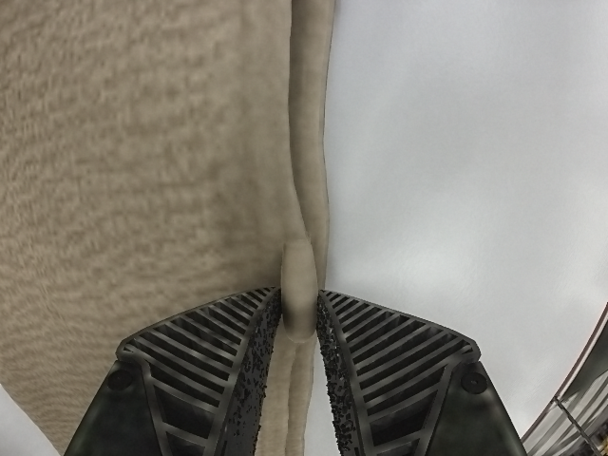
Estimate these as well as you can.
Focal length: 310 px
Q1. What's the camera depth reading for pixel (499, 166)? In centimeters, please.
A1. Approx. 9.8 cm

Q2. Please tell me the depth of pixel (125, 113) as seen from the camera. In centimeters, please.
A2. Approx. 6.6 cm

Q3. Where along the depth axis is pixel (587, 179), counting from the camera? In centimeters, please.
A3. Approx. 10.7 cm

Q4. what is distance between pixel (164, 54) and pixel (587, 179)
In centimeters, please.
A4. Approx. 17.9 cm

